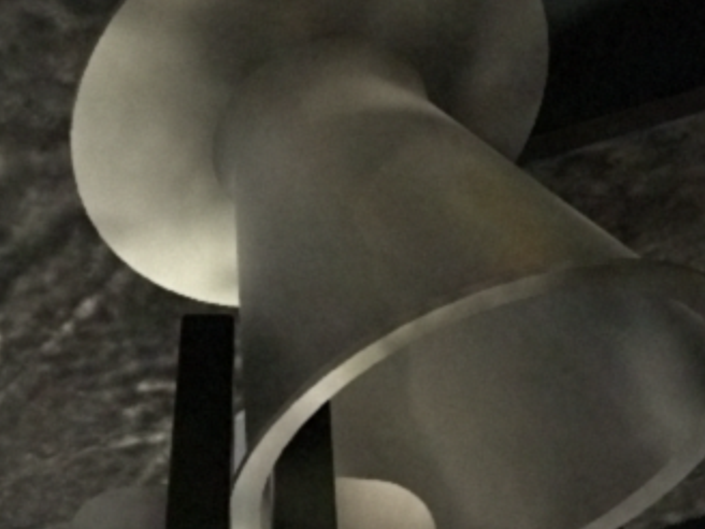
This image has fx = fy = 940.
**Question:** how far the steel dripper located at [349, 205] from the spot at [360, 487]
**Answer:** 36 millimetres

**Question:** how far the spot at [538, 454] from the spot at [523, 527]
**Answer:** 12 millimetres

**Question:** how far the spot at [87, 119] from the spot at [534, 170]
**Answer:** 188 millimetres

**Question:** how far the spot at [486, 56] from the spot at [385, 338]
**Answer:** 92 millimetres

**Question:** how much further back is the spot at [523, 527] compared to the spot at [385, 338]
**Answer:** 52 millimetres

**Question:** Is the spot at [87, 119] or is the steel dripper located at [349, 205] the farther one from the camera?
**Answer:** The spot at [87, 119]

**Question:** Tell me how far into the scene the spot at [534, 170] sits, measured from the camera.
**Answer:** 315 millimetres

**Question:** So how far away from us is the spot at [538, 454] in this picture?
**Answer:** 155 millimetres

